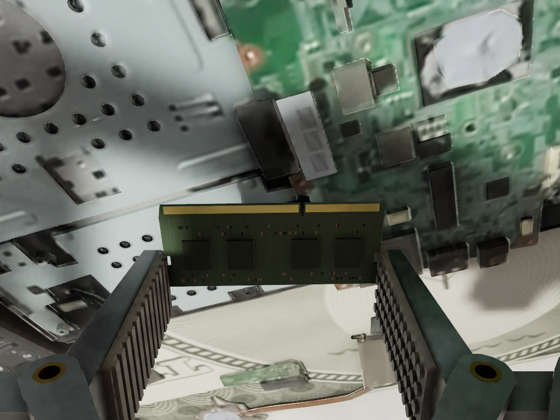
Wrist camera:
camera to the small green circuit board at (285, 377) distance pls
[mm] 320 millimeters
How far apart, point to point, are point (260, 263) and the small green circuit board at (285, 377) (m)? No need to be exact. 0.19 meters
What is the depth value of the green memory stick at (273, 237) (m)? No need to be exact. 0.15 meters
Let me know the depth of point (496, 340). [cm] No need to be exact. 30 centimeters
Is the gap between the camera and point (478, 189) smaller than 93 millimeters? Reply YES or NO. NO
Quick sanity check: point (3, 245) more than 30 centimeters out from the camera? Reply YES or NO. NO
